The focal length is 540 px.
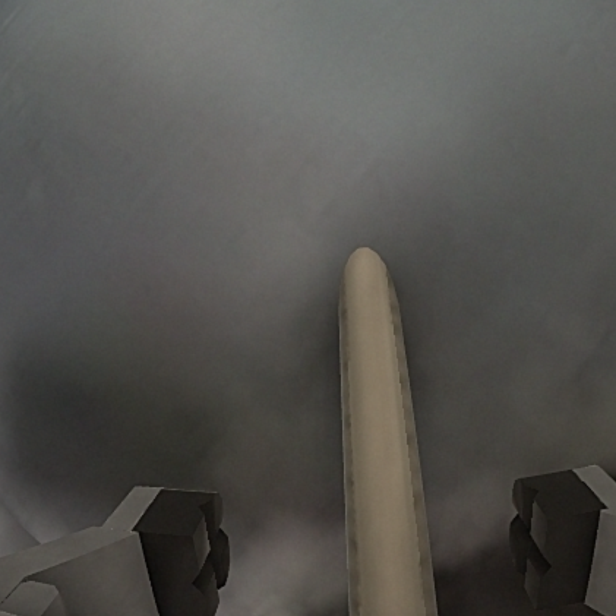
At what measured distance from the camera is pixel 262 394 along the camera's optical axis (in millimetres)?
112

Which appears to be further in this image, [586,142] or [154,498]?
[586,142]

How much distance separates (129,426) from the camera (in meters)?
0.116

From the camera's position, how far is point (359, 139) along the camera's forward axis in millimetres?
111

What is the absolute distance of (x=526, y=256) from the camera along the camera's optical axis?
0.105 meters

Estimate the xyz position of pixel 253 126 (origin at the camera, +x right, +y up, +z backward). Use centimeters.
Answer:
(-1.3, 4.0, -11.5)

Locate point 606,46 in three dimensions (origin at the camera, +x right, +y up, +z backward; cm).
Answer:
(7.1, 6.1, -10.3)

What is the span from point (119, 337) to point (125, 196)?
32 millimetres

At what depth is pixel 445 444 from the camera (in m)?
0.106

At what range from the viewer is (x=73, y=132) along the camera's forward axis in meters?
0.122

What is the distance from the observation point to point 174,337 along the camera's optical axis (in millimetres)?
115

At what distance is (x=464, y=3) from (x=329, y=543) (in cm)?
12.7

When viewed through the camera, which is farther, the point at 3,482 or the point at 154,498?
the point at 3,482

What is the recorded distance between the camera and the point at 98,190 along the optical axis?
120 mm

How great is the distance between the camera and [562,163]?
10.4cm

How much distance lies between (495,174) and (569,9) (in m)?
0.050

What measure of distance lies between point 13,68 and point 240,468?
12.4cm

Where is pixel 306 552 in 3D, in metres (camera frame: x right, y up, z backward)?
(-0.001, -0.053, -0.109)

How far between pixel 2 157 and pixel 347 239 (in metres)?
0.096

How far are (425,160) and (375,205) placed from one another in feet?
0.048
